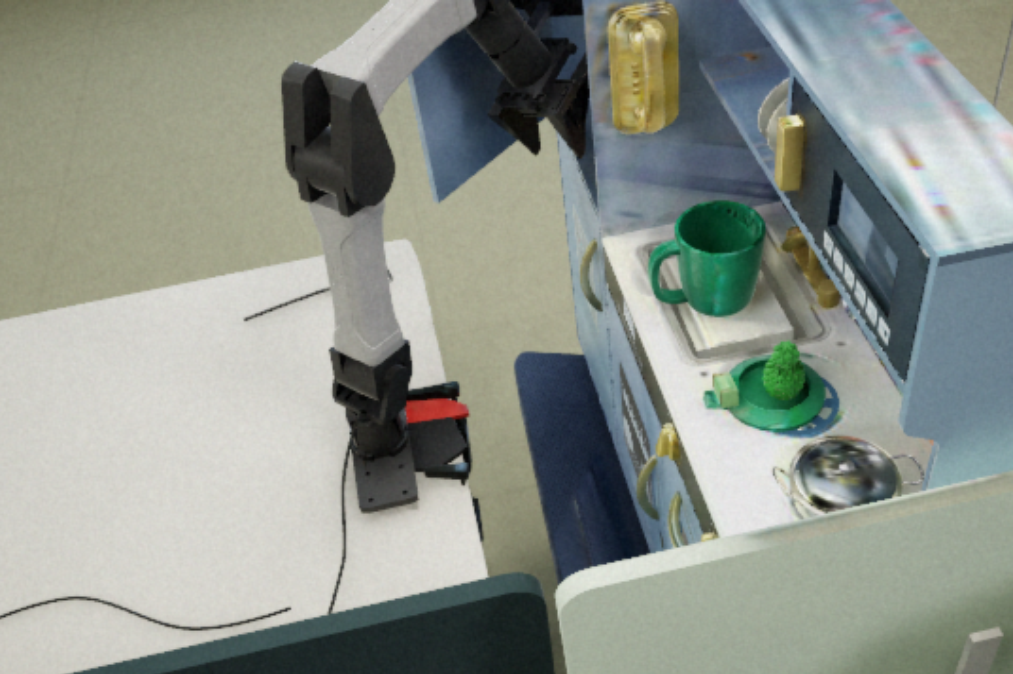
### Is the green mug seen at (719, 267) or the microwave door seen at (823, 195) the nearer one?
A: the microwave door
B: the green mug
A

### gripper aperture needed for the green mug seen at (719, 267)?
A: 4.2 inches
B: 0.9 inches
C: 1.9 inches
A

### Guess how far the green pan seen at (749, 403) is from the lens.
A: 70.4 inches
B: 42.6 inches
B

